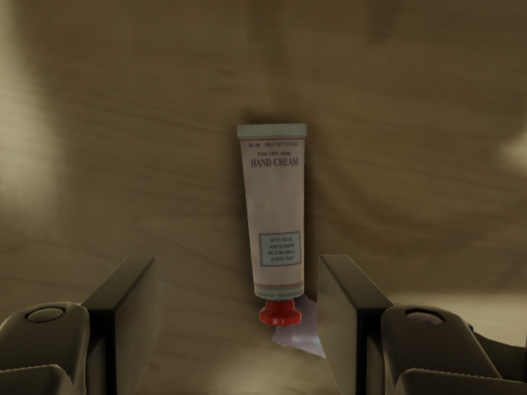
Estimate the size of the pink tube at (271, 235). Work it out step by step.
Actual size ≈ 7.1 cm
Edges: (271, 124), (271, 300)
Size in pixels = 300 − 124 = 176 px
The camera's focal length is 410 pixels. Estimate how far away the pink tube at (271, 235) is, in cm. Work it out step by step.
Distance from the camera = focal length × actual size ÷ size in pixels = 410 × 7.1 ÷ 176 = 16.5 cm
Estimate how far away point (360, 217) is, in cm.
17.6
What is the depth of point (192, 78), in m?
0.172
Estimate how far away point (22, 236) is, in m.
0.177
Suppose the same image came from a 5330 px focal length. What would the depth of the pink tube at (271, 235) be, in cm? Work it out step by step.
Distance from the camera = focal length × actual size ÷ size in pixels = 5330 × 7.1 ÷ 176 = 215.0 cm
